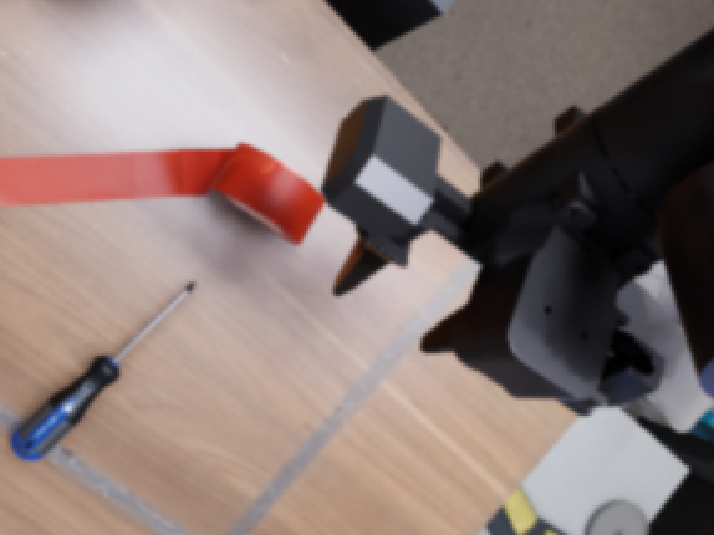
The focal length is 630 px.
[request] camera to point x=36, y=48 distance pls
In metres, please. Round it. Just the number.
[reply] 0.49
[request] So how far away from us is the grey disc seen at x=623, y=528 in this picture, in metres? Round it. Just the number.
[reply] 1.54
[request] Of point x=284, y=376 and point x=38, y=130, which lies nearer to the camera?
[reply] point x=38, y=130
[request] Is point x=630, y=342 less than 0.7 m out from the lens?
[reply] yes
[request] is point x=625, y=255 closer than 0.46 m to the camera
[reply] yes
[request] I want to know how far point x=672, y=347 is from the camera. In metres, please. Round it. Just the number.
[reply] 1.51
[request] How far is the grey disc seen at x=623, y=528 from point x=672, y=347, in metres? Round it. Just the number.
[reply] 0.43
